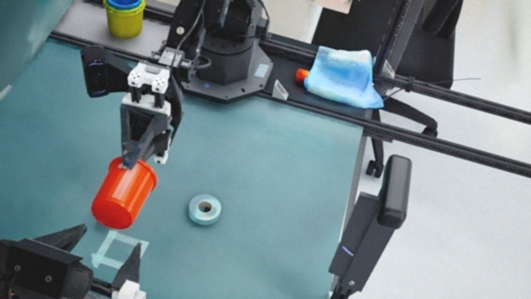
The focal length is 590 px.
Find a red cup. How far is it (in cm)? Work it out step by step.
Pixel: (126, 199)
Endpoints: (109, 227), (139, 159)
Apparent span = √((139 − 109)² + (227 − 159)²) = 74 px
True span ≈ 8.8 cm
Distance = focal length × true span / apparent span = 590 × 8.8 / 74 = 70.2 cm
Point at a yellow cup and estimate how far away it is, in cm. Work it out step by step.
Pixel: (122, 26)
Endpoints: (107, 19), (142, 19)
Apparent span = 142 − 107 = 35 px
True span ≈ 7.1 cm
Distance = focal length × true span / apparent span = 590 × 7.1 / 35 = 119.7 cm
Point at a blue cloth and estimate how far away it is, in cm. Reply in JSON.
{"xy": [343, 76], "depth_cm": 125.0}
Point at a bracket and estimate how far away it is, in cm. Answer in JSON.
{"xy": [278, 93], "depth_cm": 115.9}
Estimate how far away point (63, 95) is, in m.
1.117
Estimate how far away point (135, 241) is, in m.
0.932
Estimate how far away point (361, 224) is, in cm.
71.0
